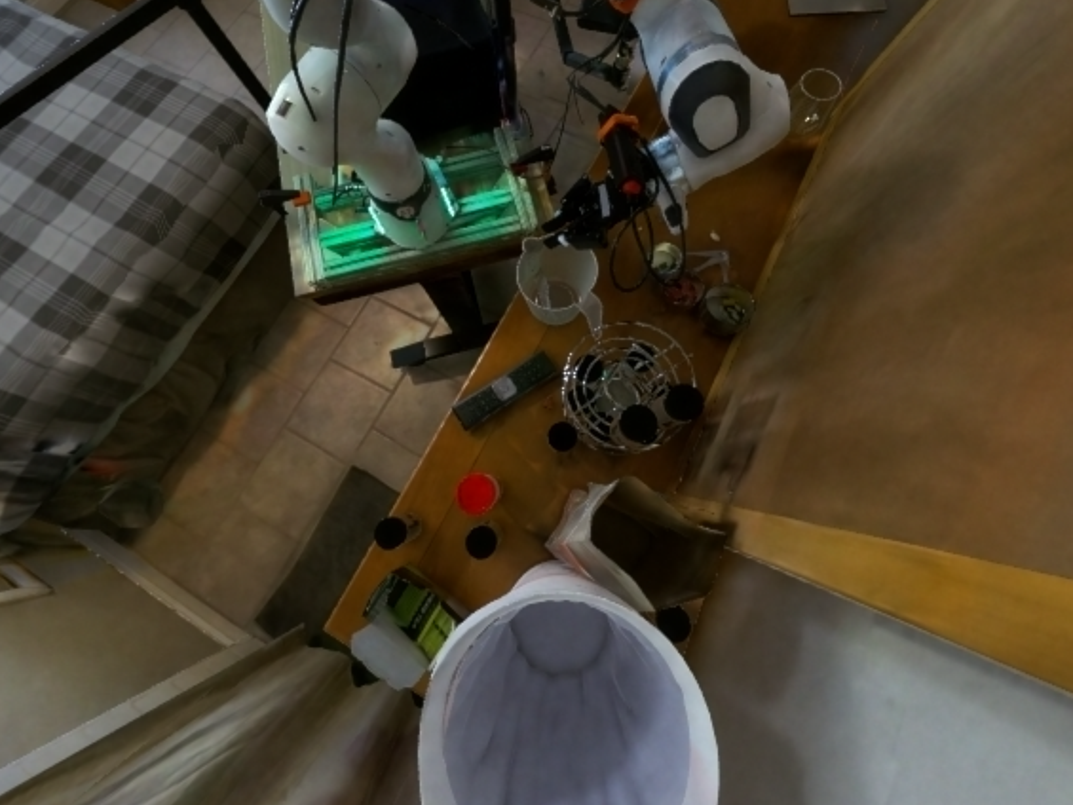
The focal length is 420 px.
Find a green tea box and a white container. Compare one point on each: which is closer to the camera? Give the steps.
Green tea box: pixel (405, 667), depth ≈ 54.2 cm
White container: pixel (557, 773), depth ≈ 44.1 cm
Comparison: 44.1 < 54.2
Closer to the camera: white container
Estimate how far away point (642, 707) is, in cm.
46.1
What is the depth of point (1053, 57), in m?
0.351
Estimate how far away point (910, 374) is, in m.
0.325
